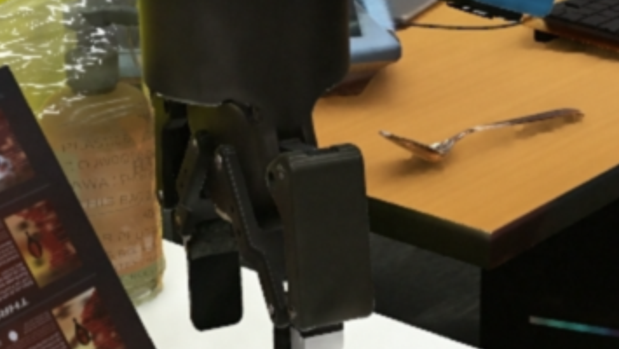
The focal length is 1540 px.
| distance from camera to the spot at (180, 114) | 60 centimeters |
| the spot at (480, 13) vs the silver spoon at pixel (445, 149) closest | the spot at (480, 13) |
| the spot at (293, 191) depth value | 50 centimeters |
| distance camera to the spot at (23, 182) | 66 centimeters |
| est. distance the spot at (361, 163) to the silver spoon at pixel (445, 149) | 61 centimeters |
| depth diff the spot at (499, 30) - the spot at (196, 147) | 87 centimeters |
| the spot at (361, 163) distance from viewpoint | 50 centimeters |
